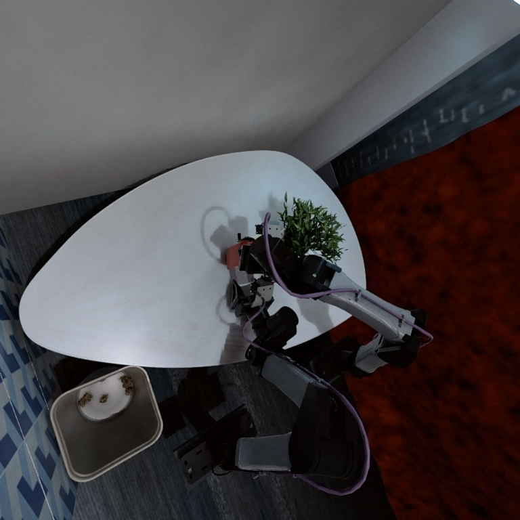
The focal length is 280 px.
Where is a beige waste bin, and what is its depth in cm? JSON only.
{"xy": [124, 419], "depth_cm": 83.6}
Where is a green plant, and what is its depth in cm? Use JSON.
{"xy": [298, 230], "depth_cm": 75.4}
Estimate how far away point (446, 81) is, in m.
0.780
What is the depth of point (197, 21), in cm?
46.2
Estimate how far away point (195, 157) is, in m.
0.989
